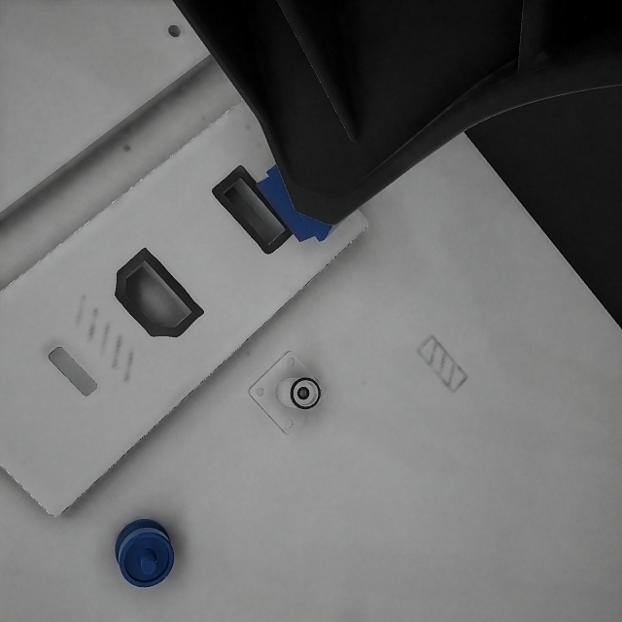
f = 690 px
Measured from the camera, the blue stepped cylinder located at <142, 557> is 17 cm away.
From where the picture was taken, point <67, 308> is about 17 cm away.
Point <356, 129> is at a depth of 13 cm.
